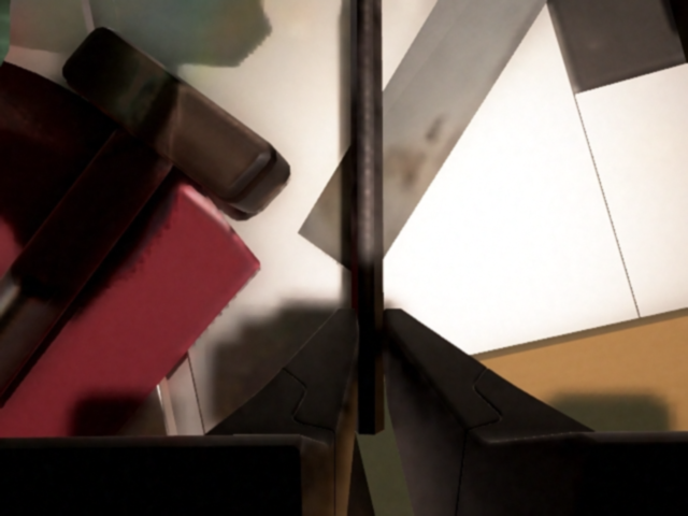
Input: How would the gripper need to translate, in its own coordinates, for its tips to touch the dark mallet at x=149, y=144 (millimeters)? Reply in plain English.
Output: Roughly 70 mm left, 32 mm up and 72 mm forward.
